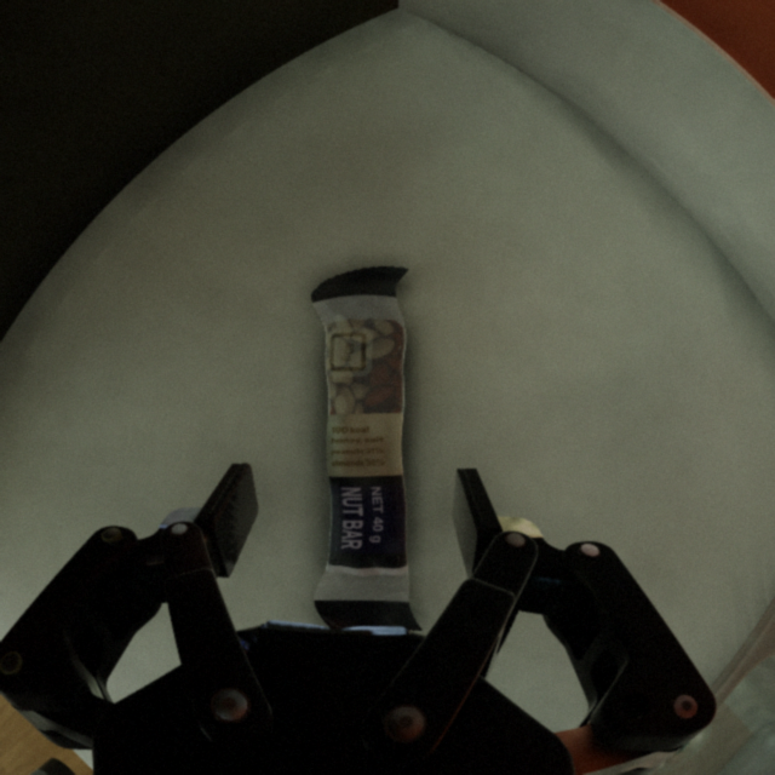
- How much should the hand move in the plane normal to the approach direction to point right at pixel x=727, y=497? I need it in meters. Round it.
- Right: 0.22 meters, down: 0.04 meters.
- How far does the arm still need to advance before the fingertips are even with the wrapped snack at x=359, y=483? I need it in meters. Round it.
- 0.01 meters.
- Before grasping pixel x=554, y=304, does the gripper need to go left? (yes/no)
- No.
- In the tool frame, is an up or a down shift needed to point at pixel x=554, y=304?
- Up.
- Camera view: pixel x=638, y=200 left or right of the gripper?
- Right.
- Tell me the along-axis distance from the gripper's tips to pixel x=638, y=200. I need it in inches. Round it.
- 4 inches.
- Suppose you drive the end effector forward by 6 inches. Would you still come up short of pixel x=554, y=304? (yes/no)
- No.
